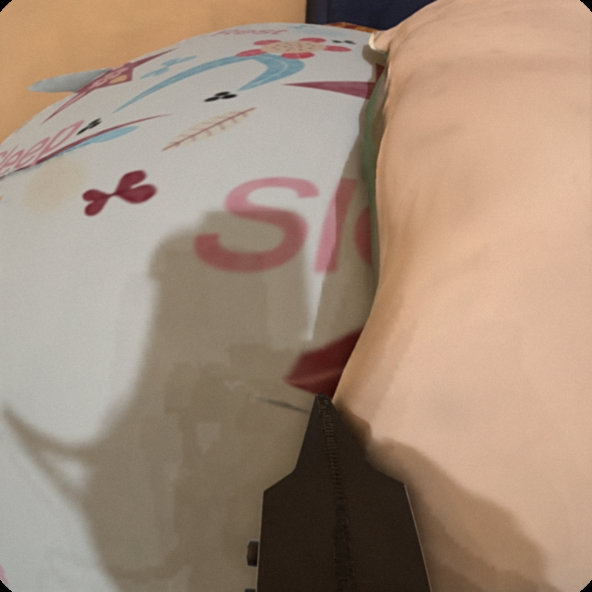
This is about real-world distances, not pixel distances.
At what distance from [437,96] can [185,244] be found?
0.448 feet

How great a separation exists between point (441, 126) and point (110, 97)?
39.5 cm

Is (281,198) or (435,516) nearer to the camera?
(435,516)

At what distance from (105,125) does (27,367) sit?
24.3cm

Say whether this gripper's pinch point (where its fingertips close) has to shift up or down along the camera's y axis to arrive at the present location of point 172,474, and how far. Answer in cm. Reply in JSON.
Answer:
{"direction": "down", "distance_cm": 4.2}

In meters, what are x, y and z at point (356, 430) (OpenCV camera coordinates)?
(0.014, 0.032, 0.061)

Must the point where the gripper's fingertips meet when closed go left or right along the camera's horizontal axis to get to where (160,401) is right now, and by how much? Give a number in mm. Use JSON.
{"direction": "left", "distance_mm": 62}

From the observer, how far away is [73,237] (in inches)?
5.53

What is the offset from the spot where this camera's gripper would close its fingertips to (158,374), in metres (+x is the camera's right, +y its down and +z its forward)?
(-0.064, 0.005, 0.029)

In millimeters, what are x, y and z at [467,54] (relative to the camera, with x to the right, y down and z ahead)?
(88, -124, 88)

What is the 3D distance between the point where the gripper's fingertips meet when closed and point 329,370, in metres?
0.031

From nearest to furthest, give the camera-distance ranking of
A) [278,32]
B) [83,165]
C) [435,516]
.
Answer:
[435,516] → [83,165] → [278,32]

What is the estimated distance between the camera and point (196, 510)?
3.22 inches

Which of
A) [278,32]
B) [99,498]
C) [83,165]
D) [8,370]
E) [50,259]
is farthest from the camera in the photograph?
[278,32]

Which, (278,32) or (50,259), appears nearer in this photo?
(50,259)

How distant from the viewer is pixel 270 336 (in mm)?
113

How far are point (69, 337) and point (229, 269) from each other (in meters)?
0.094

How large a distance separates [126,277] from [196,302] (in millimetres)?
45

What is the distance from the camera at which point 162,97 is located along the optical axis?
0.735 feet

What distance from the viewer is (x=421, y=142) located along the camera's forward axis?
0.249 ft

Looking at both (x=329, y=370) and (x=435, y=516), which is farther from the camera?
(x=329, y=370)

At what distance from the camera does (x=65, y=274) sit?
5.05 inches

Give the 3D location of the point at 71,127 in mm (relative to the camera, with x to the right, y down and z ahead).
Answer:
(-270, -203, 220)

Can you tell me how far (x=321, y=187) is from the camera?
15.3 cm

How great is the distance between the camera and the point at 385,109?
0.146m

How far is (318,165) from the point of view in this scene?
16.2 centimetres

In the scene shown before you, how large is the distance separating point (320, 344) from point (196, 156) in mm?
149
